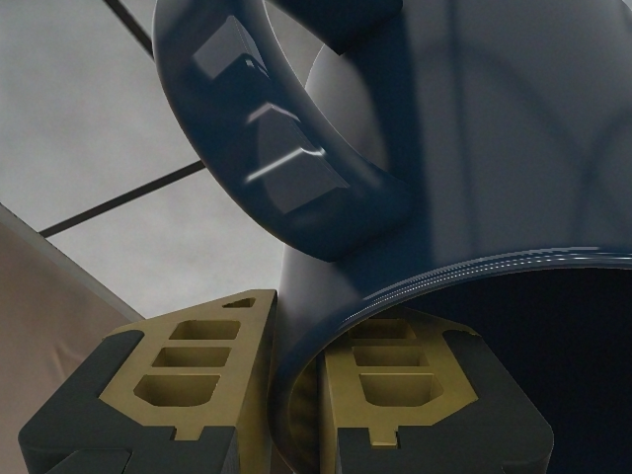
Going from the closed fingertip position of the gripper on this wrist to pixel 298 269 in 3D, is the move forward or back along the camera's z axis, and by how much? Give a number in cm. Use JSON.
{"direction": "back", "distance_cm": 3.0}

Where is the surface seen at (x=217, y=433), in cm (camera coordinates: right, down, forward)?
(-1.2, 2.3, 8.7)

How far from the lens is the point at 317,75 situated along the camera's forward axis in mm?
161

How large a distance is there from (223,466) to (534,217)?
50mm

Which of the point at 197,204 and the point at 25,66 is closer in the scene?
the point at 25,66

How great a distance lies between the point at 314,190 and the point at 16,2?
0.517 ft

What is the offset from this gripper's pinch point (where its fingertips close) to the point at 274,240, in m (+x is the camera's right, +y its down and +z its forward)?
(-0.013, -0.013, 0.138)

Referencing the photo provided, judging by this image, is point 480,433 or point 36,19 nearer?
point 480,433

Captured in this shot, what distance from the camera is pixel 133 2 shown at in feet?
0.70

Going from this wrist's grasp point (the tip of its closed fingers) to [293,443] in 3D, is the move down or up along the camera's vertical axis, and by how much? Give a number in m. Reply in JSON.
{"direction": "down", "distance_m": 0.023}

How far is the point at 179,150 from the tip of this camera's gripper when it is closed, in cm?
12.0

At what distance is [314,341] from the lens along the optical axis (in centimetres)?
10.7

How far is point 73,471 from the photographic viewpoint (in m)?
0.08

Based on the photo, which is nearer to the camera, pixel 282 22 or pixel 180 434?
pixel 180 434

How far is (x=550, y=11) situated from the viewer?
0.13 meters

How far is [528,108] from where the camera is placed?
0.11 meters

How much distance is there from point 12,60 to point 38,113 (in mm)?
21

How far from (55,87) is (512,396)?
189 mm

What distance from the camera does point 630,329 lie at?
165 millimetres

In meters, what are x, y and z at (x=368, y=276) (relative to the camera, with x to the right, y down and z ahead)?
(0.007, 0.005, 0.102)

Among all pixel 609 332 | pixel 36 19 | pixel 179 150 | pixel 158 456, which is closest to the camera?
pixel 158 456

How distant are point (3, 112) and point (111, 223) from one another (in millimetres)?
59

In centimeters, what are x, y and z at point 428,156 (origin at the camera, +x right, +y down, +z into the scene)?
(1.7, -1.2, 11.2)

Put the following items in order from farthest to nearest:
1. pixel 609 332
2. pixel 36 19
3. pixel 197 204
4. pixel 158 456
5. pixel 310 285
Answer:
pixel 197 204, pixel 36 19, pixel 609 332, pixel 310 285, pixel 158 456

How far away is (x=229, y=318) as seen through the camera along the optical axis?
12.8 centimetres

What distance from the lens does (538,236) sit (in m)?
0.09

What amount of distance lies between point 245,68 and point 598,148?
0.171 ft
